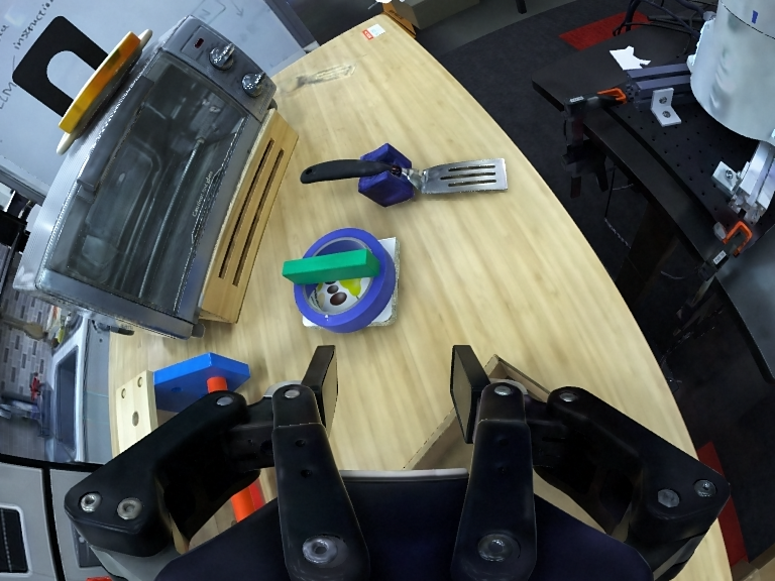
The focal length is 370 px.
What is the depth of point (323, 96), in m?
0.547
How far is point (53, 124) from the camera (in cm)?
75.0
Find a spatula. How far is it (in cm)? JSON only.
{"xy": [389, 185], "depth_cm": 36.5}
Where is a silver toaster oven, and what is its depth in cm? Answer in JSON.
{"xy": [175, 180], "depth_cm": 34.7}
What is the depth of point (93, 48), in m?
0.339
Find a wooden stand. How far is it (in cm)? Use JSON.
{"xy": [216, 306], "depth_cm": 40.4}
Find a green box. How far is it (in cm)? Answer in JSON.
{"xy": [347, 260], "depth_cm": 31.6}
